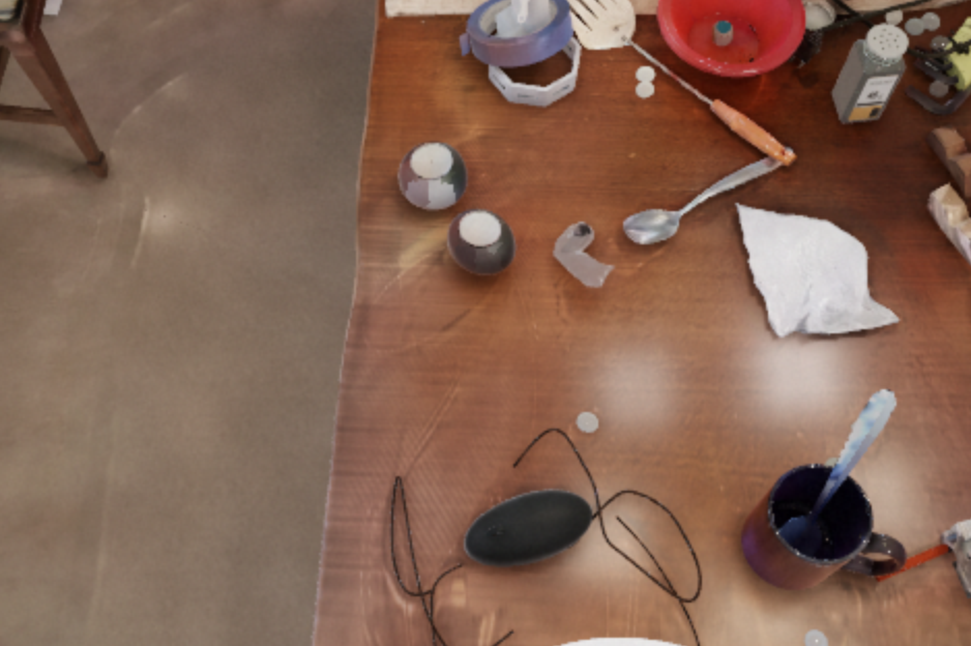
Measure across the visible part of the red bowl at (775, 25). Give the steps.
Real span ≈ 15.1 cm
Edge pixels: (656, 16), (804, 16)
Span in pixels = 804 − 656 = 148 px
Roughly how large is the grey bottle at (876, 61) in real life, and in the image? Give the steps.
Real span ≈ 10.8 cm
Edge pixels: (846, 121), (894, 27)
Span in pixels = √((894 − 846)² + (121 − 27)²) = 106 px
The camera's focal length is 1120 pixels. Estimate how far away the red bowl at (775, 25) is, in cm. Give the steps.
Distance from the camera = focal length × real span / span in pixels = 1120 × 15.1 / 148 = 114.3 cm
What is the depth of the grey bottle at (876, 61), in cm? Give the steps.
Distance from the camera = focal length × real span / span in pixels = 1120 × 10.8 / 106 = 114.1 cm
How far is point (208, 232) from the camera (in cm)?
200.8
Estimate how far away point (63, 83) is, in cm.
183.3
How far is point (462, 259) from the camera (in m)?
1.040
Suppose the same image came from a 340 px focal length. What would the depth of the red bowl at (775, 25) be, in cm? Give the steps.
Distance from the camera = focal length × real span / span in pixels = 340 × 15.1 / 148 = 34.7 cm
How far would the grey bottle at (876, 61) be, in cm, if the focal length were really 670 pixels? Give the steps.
Distance from the camera = focal length × real span / span in pixels = 670 × 10.8 / 106 = 68.3 cm
